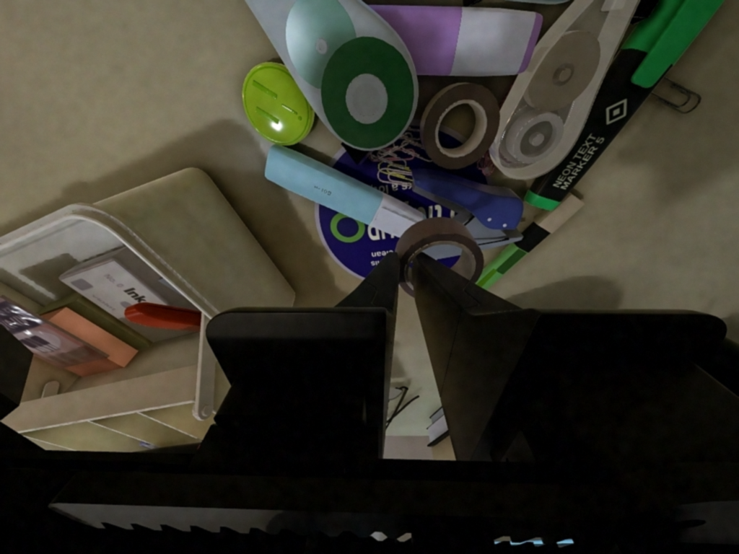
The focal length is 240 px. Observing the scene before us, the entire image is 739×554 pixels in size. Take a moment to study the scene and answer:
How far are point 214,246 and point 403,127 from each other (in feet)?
0.43

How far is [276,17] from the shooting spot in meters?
0.10

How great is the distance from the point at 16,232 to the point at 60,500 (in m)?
0.15

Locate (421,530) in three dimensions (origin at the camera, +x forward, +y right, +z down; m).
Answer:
(0.030, 0.006, 0.031)

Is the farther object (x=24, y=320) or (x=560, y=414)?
(x=24, y=320)

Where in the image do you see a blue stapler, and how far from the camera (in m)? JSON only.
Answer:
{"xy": [478, 210], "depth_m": 0.157}

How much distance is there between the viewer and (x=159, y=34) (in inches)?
4.92

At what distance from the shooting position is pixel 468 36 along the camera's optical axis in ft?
0.36

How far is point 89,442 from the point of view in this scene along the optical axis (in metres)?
0.20

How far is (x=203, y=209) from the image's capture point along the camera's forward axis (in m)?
0.15

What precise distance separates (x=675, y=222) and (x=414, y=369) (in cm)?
27.2

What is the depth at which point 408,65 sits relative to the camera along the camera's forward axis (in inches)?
4.11

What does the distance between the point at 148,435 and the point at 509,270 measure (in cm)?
31.1

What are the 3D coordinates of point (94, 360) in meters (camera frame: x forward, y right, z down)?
(0.234, -0.263, 0.080)

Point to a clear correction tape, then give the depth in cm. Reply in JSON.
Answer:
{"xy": [537, 143], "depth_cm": 13.4}

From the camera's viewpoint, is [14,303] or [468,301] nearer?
[468,301]

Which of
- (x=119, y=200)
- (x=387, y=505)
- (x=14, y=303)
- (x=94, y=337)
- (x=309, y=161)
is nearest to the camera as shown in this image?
(x=387, y=505)

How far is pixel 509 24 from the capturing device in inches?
4.23

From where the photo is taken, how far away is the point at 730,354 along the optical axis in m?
0.22
